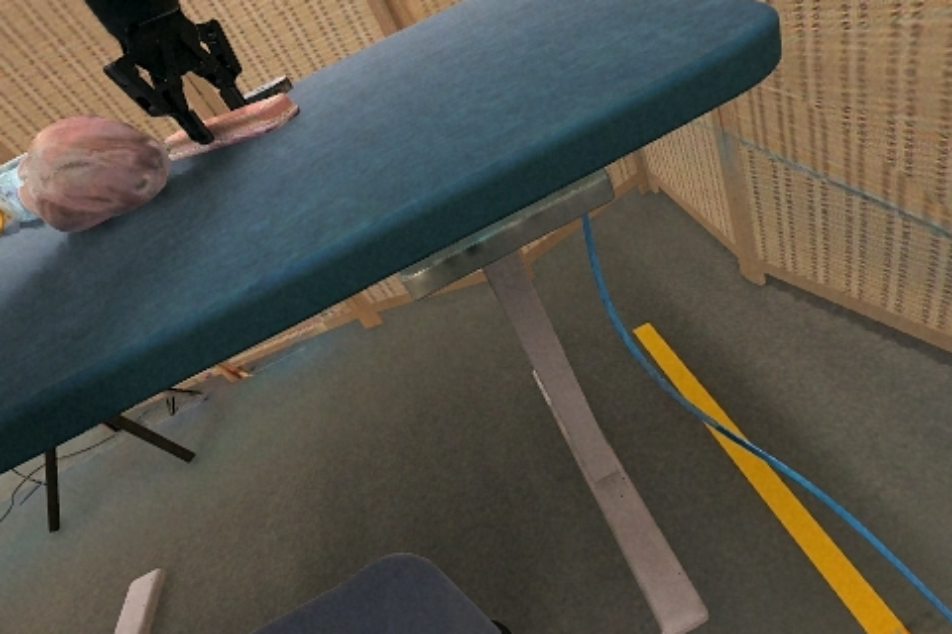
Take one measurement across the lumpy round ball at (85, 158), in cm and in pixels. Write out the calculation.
True size: about 9.7 cm
Opposite edges: (69, 118), (110, 217)
Apparent size = sqrt((110 - 69)^2 + (217 - 118)^2) = 107 px
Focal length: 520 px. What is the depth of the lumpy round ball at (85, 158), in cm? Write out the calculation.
Distance = focal length * true size / apparent size = 520 * 9.7 / 107 = 47.1 cm
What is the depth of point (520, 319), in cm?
70.4
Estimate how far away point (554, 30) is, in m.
0.435
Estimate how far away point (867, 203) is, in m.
0.830
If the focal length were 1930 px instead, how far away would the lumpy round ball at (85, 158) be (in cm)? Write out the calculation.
Distance = focal length * true size / apparent size = 1930 * 9.7 / 107 = 175.0 cm
